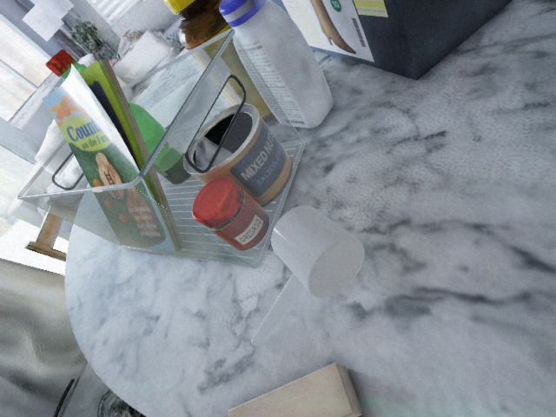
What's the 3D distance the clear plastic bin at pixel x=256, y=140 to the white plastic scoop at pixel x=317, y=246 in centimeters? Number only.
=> 11.2
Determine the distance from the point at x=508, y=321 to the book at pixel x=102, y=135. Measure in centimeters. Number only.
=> 35.6
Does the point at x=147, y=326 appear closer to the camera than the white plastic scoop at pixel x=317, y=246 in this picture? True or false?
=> False.
